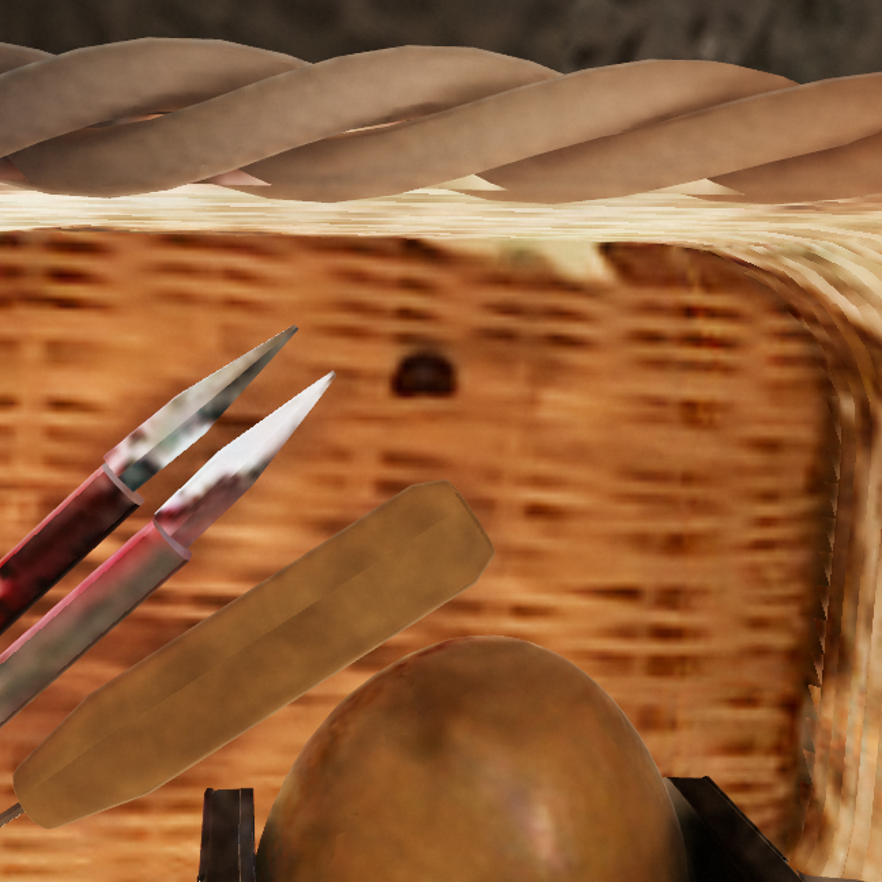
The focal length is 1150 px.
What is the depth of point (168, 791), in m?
0.216
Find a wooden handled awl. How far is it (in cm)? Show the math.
Location: (443, 536)
Opposite edges: (118, 675), (181, 773)
Size in the image = √((181 - 118)² + (773 - 675)²) = 117 px
Real size ≈ 2.1 cm
Depth = focal length × real size / size in the image = 1150 × 2.1 / 117 = 20.6 cm
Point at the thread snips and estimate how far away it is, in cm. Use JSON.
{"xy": [101, 508], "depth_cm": 19.6}
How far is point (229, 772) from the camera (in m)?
0.216
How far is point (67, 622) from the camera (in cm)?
19.9
